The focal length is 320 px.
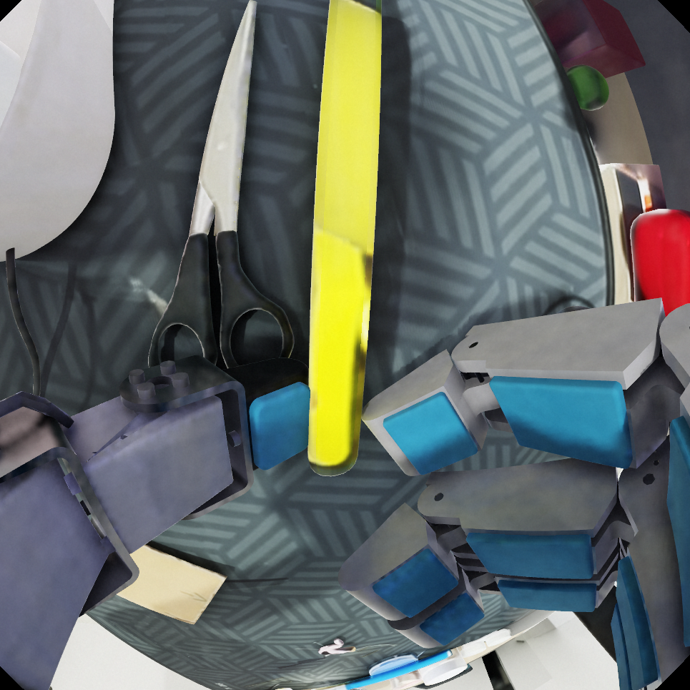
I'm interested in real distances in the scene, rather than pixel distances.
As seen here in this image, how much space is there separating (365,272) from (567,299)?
125 mm

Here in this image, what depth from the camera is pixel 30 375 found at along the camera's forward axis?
9.0 centimetres

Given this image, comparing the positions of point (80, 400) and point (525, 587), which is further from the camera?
point (80, 400)

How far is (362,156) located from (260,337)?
6.9 centimetres

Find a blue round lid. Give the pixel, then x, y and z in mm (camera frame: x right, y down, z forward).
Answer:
(391, 660), at (48, 314, 210)

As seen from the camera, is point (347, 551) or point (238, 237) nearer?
point (238, 237)

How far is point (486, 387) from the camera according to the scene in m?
0.079

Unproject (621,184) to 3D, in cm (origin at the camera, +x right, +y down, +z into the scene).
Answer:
(14.9, -8.6, 11.3)

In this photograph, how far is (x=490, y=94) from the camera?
104 mm

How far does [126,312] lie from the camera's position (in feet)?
0.318

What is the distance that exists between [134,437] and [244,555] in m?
0.126

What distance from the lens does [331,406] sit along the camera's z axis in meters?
0.086

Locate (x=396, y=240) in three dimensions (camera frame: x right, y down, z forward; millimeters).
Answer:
(19, -38, 113)

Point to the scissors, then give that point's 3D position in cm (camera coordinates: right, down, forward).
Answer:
(220, 199), at (-3.9, -4.6, 9.0)

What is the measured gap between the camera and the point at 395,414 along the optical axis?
0.269 feet

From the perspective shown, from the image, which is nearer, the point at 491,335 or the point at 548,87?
the point at 491,335

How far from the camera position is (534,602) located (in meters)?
0.066

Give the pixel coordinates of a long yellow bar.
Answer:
(350,242)

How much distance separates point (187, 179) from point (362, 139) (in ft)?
0.204

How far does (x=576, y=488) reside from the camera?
0.181ft
